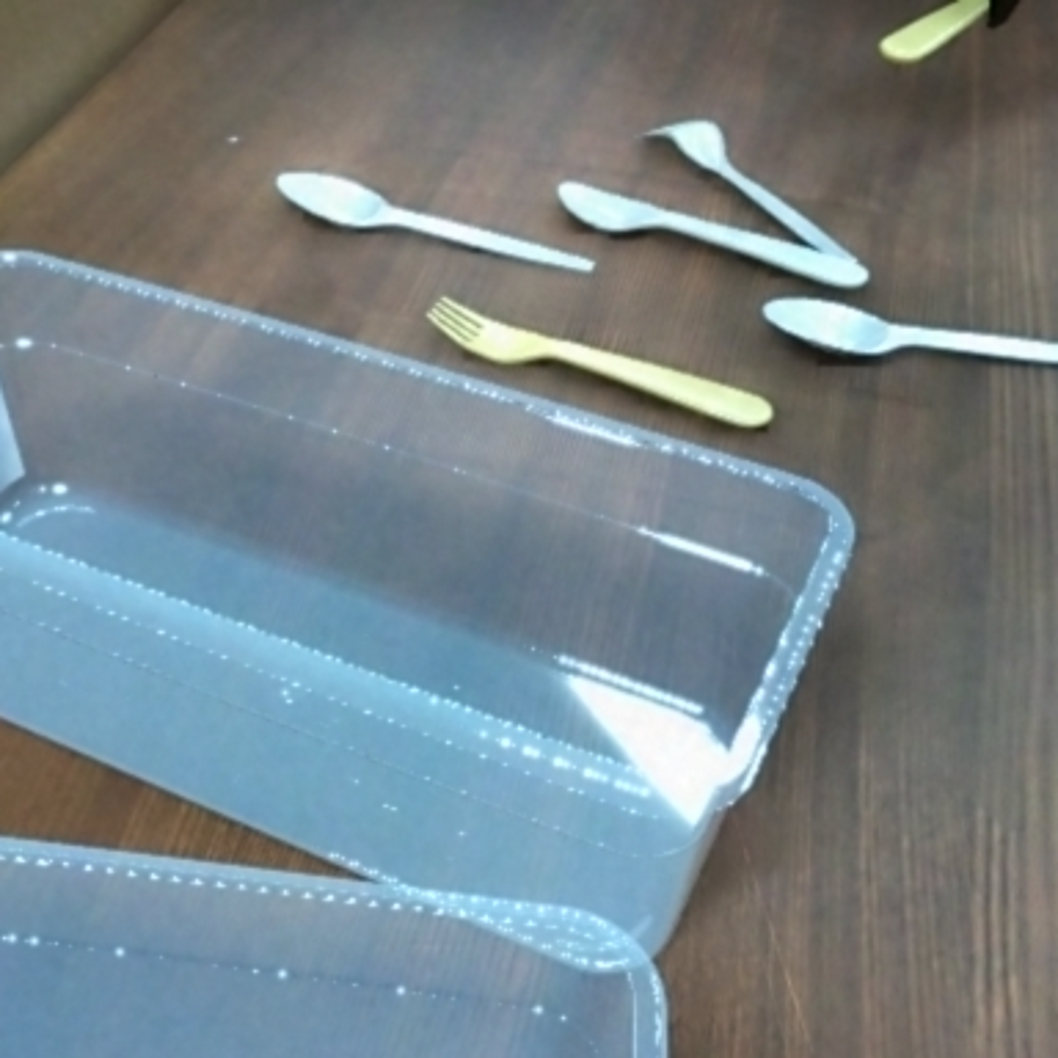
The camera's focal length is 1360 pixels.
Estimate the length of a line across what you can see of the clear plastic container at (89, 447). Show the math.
Real size ~ 15.6 cm
Edges: (199, 806), (340, 339)
Size in pixels = sqrt((340 - 199)**2 + (806 - 339)**2) = 488 px
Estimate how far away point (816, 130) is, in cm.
77.2
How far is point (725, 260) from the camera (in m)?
0.673
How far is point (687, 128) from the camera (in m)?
0.737
